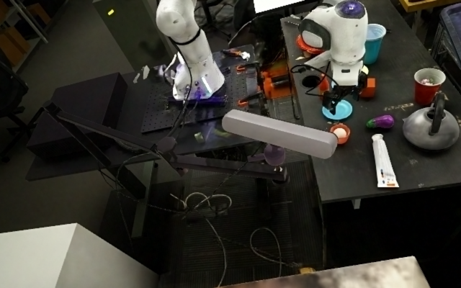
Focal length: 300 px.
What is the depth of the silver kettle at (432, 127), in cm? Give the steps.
True span ≈ 13.2 cm
Endpoints: (418, 110), (449, 147)
Span in pixels = √((449 − 418)² + (147 − 110)²) = 48 px
Distance = focal length × true span ÷ span in pixels = 300 × 13.2 ÷ 48 = 82.5 cm
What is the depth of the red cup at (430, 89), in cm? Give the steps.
True span ≈ 11.0 cm
Endpoints: (430, 68), (430, 103)
Span in pixels = 103 − 68 = 35 px
Distance = focal length × true span ÷ span in pixels = 300 × 11.0 ÷ 35 = 94.3 cm
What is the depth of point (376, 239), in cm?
145.2
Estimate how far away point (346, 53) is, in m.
0.77
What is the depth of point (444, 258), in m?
1.32
